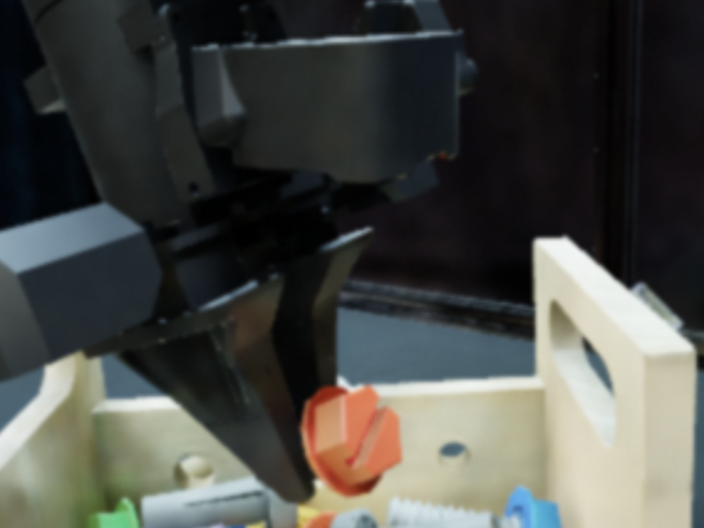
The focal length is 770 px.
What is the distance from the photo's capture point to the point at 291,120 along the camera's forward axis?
17.8 cm

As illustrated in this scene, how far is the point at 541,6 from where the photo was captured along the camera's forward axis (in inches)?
20.08

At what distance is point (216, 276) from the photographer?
197 mm

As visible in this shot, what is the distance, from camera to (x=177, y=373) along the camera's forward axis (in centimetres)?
22.2

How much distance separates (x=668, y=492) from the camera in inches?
7.37

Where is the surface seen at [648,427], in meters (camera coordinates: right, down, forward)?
(0.070, 0.039, 0.183)

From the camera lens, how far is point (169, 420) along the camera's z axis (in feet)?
1.00

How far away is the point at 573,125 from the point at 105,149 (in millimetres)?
381

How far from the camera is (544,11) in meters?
0.51

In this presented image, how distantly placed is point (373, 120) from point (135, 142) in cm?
7.0

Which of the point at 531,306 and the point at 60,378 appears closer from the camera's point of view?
the point at 60,378

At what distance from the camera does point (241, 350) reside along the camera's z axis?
0.20 metres

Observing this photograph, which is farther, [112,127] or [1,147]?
[1,147]

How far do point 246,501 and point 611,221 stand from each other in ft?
1.05

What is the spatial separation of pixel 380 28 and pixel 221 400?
11.6 centimetres

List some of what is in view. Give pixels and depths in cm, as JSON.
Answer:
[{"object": "red headed screw", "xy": [360, 452], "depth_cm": 21.9}]

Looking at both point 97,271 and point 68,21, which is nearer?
point 97,271

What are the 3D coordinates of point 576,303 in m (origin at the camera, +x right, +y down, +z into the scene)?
(0.070, 0.012, 0.240)
